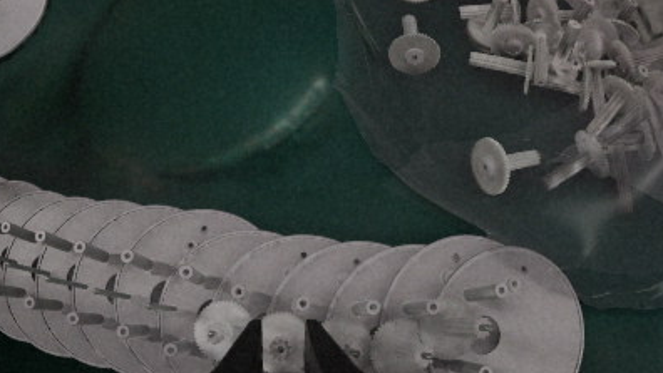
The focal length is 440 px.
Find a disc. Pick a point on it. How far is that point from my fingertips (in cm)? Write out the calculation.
Where the fingertips would meet: pixel (283, 336), depth ≈ 12.0 cm
Disc: pixel (216, 251), depth ≈ 15.3 cm
Forward = object depth − fingertip depth = 15.3 − 12.0 = 3.3 cm
Right of the fingertips ≈ -2.3 cm
Down from the fingertips ≈ -2.4 cm
Distance = √(forward² + right² + down²) = √(3.3² + (-2.3)² + (-2.4)²) = 4.7 cm
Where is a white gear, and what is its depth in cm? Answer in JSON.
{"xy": [417, 56], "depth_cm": 15.3}
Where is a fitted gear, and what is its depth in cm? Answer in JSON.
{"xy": [400, 348], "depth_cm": 12.5}
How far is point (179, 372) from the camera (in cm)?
14.6
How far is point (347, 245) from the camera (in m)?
0.15
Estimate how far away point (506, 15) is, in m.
0.15
